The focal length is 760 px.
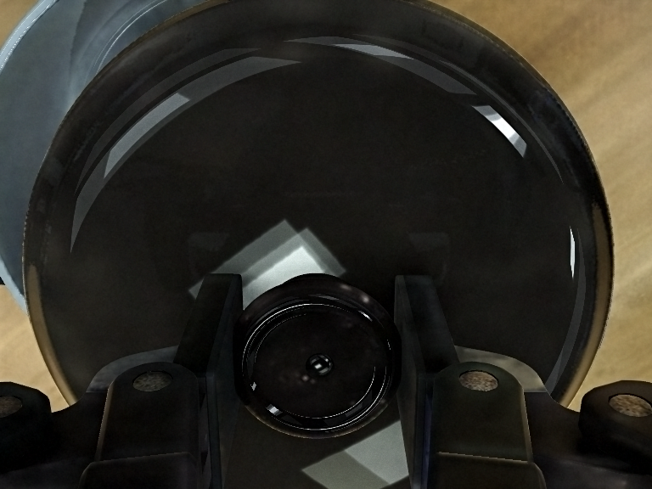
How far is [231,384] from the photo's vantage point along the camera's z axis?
0.128m

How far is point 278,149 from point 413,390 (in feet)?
0.165

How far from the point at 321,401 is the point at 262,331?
0.017 m

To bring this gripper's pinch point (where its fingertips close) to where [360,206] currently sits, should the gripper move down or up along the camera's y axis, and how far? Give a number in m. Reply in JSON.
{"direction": "up", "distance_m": 0.022}

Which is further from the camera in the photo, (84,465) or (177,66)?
(177,66)

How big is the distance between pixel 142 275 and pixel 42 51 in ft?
0.283

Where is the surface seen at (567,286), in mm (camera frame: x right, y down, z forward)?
(47, 8, 148)

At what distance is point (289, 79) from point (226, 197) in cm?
2.4

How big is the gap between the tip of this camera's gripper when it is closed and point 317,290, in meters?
0.023

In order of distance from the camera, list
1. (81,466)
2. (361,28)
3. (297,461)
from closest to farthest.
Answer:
1. (81,466)
2. (361,28)
3. (297,461)

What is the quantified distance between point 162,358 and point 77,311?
0.038 meters

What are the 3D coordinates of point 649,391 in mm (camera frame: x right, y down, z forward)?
(42, 19, 99)

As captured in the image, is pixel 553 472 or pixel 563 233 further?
pixel 563 233

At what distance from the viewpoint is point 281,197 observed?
13.9cm

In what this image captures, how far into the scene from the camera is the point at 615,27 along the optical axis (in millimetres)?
238

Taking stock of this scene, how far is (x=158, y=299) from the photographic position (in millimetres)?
147

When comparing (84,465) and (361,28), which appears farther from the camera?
(361,28)

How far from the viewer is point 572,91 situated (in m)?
0.245

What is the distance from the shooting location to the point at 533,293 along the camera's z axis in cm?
14.7

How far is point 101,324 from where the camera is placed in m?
0.150

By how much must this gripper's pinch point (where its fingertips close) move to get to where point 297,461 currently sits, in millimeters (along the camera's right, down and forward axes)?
(-5, 31, 12)

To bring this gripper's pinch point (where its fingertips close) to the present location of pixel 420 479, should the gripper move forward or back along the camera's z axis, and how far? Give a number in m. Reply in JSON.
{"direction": "back", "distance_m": 0.033}

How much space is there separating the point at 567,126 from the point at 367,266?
0.046 meters

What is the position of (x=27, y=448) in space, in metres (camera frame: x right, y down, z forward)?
(-0.037, 0.025, 0.093)

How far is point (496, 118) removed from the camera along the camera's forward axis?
0.136 meters

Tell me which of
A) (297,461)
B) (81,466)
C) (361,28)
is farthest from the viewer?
(297,461)

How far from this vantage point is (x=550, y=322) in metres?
0.150
